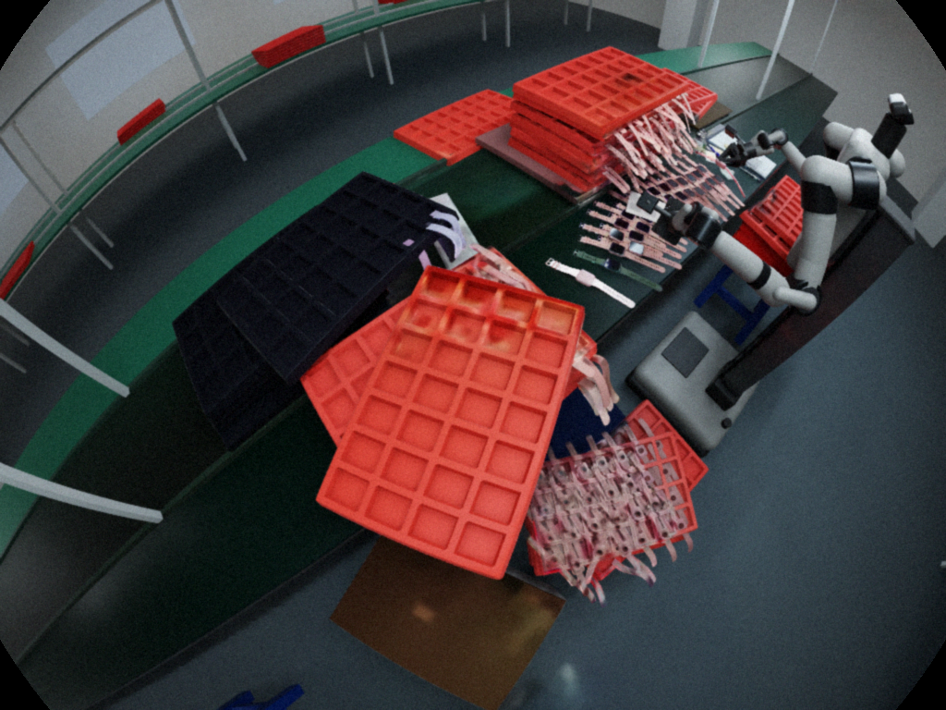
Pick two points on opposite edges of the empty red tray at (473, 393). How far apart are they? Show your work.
Real size ~ 33.0 cm
Edges: (367, 380), (548, 446)
Apparent size = sqrt((548 - 367)**2 + (446 - 380)**2) = 193 px
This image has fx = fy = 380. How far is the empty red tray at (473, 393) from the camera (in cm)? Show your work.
Distance = focal length * real size / apparent size = 380 * 33.0 / 193 = 65.0 cm
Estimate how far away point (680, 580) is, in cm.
119.8
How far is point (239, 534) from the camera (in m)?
0.670
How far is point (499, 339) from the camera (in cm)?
69.4
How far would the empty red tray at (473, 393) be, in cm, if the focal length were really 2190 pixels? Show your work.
Distance = focal length * real size / apparent size = 2190 * 33.0 / 193 = 374.5 cm
